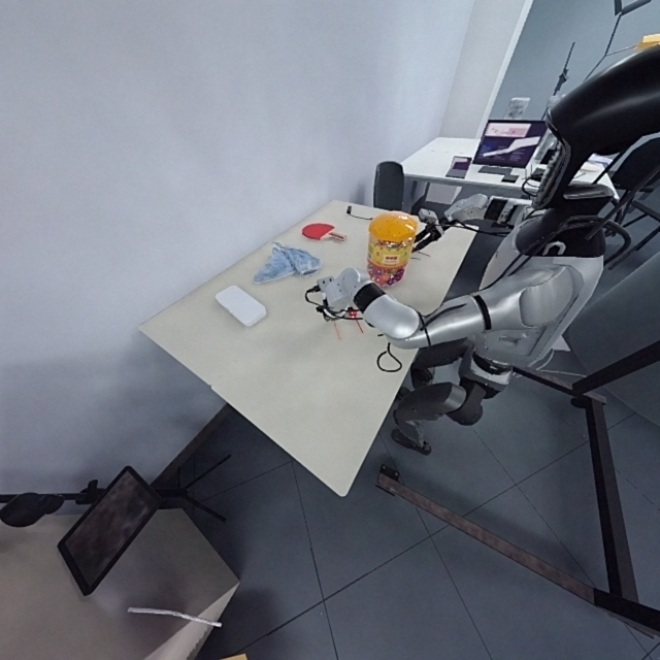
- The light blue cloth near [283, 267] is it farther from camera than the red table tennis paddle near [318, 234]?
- No
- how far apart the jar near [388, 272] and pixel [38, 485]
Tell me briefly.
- About 130.3 centimeters, straight-line.
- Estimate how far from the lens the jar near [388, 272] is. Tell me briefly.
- About 70.1 centimeters from the camera.
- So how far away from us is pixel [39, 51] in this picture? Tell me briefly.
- Somewhere near 39.2 centimeters.
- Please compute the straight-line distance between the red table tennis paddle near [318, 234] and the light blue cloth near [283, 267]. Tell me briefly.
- That's roughly 29.8 centimeters.
